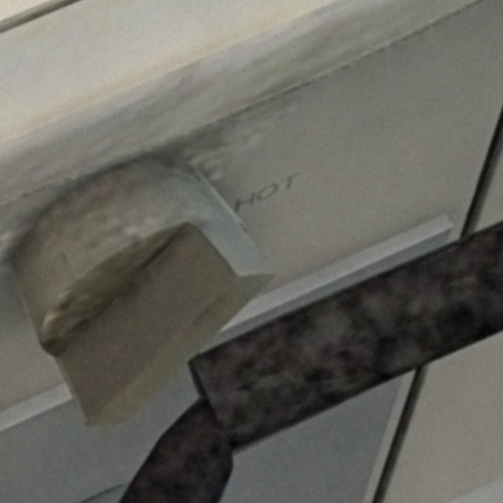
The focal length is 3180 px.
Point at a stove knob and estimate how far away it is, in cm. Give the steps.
Position in the image: (136, 290)
Edges: (45, 351), (224, 201)
Span in the image = √((224 - 45)² + (351 - 201)²) = 234 px
Actual span ≈ 4.0 cm
Depth = focal length · actual span / span in the image = 3180 · 4.0 / 234 = 54.4 cm
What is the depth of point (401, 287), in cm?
29.6
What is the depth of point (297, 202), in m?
0.578
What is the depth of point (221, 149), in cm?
54.2
